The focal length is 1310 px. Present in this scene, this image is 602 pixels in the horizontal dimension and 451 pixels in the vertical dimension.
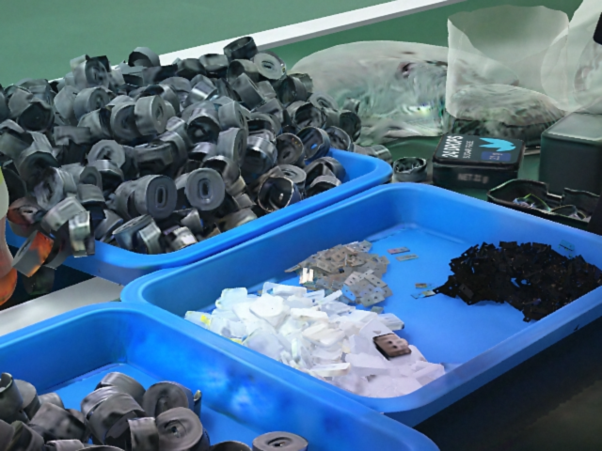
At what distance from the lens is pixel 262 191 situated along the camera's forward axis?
0.909 m

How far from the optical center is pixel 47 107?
2.948 feet

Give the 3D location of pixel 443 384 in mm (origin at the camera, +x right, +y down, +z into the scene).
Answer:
(73, 81, 667)

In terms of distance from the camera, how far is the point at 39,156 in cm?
84.0

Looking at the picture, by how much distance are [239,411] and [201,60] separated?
1.490ft

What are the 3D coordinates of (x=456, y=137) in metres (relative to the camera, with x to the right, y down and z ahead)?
(0.127, -0.072, 1.067)

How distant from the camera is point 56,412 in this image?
24.18 inches

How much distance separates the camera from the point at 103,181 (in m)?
0.879

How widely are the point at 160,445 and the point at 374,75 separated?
0.686 meters

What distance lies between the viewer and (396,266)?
2.878 feet

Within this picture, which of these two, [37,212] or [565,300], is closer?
[565,300]

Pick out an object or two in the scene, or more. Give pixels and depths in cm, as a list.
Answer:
- dark grey cylinder [150, 198]: 83.9 cm
- black mint tin [476, 176]: 101.8 cm

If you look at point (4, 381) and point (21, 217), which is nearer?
point (4, 381)

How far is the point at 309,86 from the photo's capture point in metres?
1.202

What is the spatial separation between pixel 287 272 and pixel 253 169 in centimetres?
10.8

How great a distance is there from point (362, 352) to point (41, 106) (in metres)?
0.313

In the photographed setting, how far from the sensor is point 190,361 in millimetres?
716

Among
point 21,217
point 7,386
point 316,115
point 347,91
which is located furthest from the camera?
point 347,91
